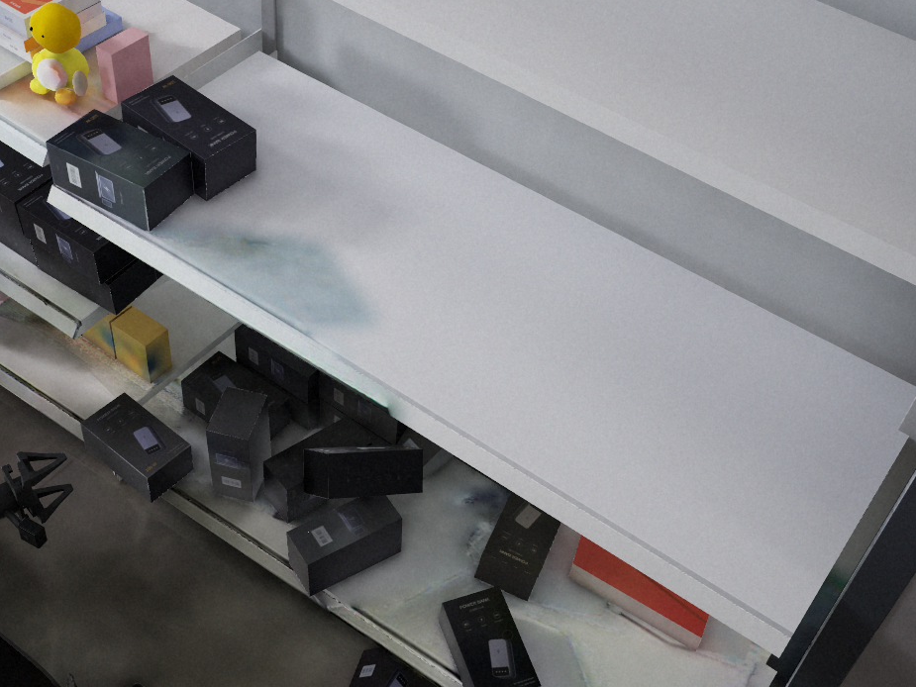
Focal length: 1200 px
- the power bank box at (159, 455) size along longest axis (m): 0.19
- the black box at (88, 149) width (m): 0.13
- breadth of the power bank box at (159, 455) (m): 0.12
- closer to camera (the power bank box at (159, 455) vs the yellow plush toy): yellow plush toy
